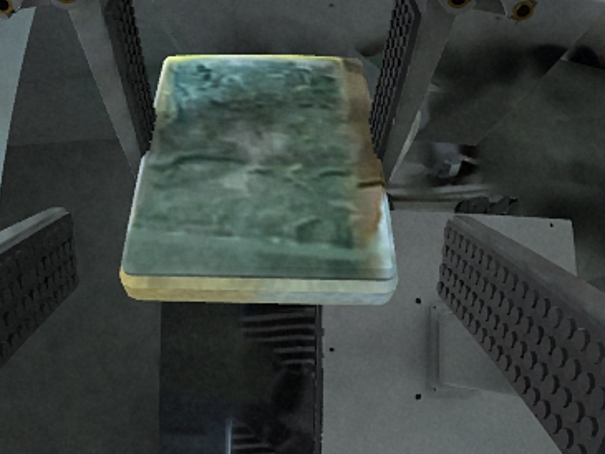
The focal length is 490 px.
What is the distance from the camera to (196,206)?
151 mm

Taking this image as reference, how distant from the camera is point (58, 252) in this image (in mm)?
103

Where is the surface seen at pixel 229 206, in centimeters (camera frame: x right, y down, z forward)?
(-2.3, -0.7, 15.2)

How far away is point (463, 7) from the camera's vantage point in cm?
11.2

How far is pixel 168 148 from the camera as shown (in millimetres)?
164

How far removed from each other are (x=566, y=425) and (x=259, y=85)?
6.25 inches

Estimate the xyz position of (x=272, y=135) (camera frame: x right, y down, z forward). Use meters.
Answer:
(-0.010, -0.032, 0.171)

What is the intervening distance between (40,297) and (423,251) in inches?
36.50

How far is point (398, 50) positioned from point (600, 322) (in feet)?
0.322

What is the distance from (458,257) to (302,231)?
0.053 meters

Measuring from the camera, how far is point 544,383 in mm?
69

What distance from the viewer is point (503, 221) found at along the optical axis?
3.287ft

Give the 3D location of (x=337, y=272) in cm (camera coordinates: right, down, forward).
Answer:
(1.0, 1.3, 14.3)

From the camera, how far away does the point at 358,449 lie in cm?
86.6

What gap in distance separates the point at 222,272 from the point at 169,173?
0.136 feet

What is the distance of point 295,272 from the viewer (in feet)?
0.467

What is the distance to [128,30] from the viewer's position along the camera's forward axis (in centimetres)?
13.2
